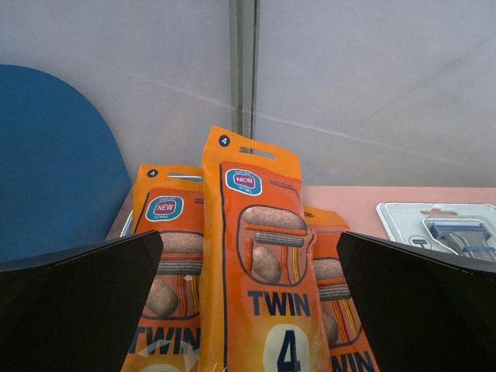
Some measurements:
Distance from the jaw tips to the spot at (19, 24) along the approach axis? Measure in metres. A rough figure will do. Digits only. 0.09
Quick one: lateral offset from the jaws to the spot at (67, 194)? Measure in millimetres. left by 111
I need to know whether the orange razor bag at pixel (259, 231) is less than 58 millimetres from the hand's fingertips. Yes
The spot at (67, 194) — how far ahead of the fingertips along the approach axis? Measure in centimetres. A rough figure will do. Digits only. 4
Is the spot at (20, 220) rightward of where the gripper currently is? No
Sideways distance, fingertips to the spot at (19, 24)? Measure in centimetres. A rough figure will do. left by 13
